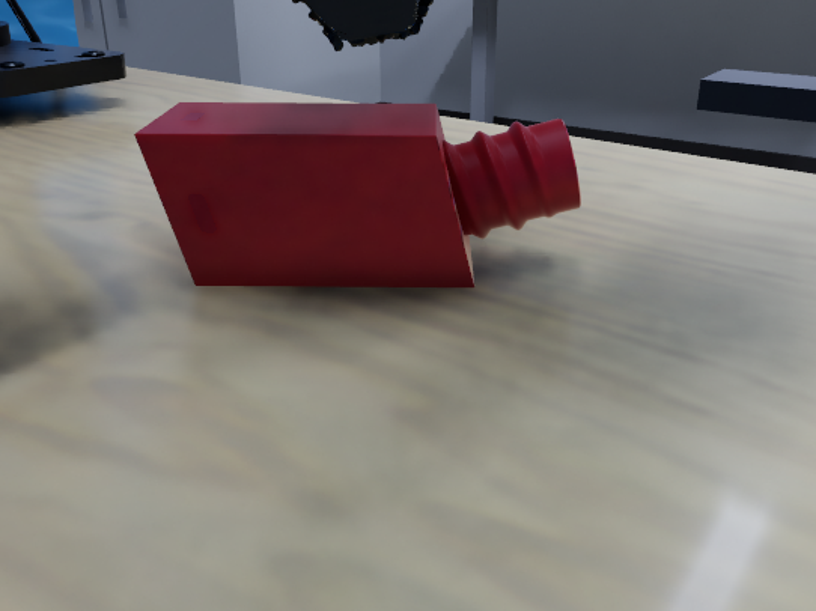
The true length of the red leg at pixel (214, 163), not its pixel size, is 9.2 centimeters.
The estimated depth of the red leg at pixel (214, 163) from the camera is 18.0 centimeters.
